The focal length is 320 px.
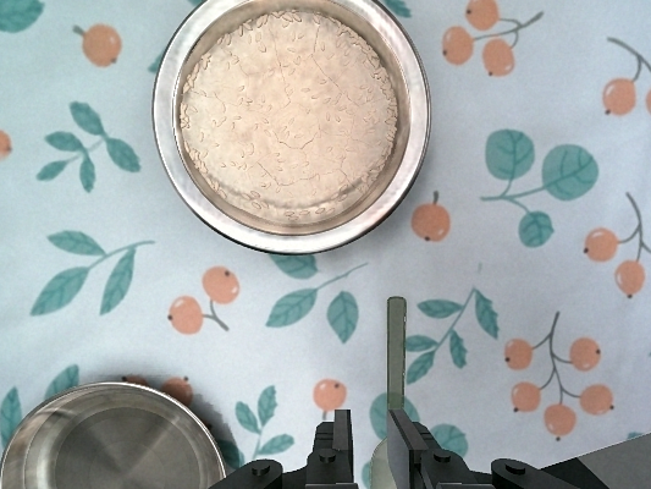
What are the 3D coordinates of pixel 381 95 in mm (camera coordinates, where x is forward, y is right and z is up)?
(168, 30, 78)

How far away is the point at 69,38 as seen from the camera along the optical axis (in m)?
0.195

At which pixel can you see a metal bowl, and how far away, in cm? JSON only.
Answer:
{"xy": [406, 139], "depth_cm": 15.8}

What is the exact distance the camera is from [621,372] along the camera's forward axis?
0.200 m

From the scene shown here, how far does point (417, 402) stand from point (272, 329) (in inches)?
4.06

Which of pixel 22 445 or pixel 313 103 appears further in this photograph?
pixel 22 445

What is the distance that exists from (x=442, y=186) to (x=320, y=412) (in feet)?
0.530

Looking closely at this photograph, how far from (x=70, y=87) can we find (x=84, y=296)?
0.414ft

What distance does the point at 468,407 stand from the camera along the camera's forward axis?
0.203 metres

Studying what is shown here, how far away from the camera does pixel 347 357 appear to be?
203mm

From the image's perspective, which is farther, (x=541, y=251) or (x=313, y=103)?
(x=541, y=251)

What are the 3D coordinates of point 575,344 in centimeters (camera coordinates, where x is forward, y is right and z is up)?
(20.0, 15.9, -6.3)

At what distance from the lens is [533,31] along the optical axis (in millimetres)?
188

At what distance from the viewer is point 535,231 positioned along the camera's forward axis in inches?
7.71

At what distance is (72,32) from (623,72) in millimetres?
330

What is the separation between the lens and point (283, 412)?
8.10 inches

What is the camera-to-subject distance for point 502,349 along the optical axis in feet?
0.659
